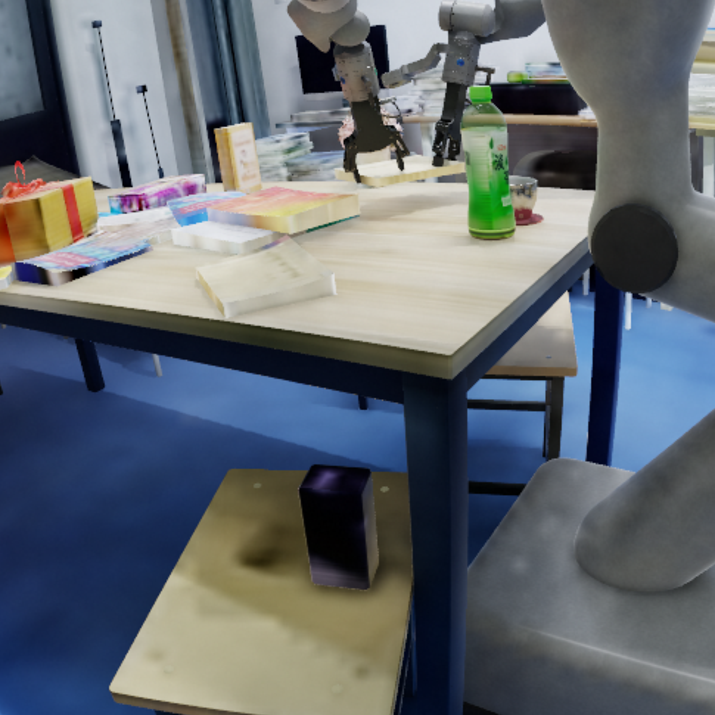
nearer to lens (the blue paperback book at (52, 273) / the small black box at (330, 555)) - The small black box.
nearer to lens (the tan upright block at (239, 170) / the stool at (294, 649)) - The stool.
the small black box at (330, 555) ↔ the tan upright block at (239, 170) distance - 100 centimeters.
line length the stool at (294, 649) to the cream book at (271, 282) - 41 centimeters.
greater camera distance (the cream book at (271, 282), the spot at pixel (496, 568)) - The spot at pixel (496, 568).
